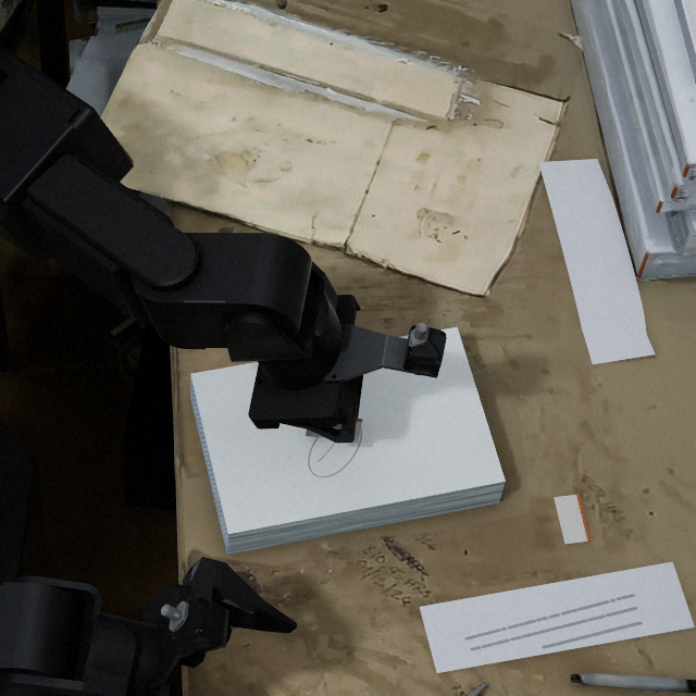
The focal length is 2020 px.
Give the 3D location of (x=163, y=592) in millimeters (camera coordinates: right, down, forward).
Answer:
(-121, 161, 1329)

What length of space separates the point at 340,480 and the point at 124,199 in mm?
283

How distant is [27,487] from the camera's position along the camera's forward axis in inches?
82.04

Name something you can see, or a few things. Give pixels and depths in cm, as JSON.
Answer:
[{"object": "marker", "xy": [621, 683], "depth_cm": 147.7}, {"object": "blank white paper strip", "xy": [622, 326], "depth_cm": 164.1}, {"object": "long white paper strip", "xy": [486, 633], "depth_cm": 149.6}, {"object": "small orange-edged strip", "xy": [569, 506], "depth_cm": 155.5}]

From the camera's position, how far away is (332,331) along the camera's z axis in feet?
4.53

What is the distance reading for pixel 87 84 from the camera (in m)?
2.12

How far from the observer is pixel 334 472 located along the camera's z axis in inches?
59.63

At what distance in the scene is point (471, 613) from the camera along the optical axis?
150.3 centimetres

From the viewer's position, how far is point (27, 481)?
208.7 cm

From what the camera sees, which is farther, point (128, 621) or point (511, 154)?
point (511, 154)

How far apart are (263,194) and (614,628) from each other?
46.4 centimetres

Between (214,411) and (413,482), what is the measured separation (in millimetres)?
160

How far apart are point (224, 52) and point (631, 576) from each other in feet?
1.91

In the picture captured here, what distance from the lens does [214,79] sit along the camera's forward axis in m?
1.74

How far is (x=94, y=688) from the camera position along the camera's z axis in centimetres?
126.5

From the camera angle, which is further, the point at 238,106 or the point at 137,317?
the point at 238,106

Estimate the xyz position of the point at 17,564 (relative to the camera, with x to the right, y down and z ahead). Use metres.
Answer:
(-0.333, 0.219, 2.040)

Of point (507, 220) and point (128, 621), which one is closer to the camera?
point (128, 621)
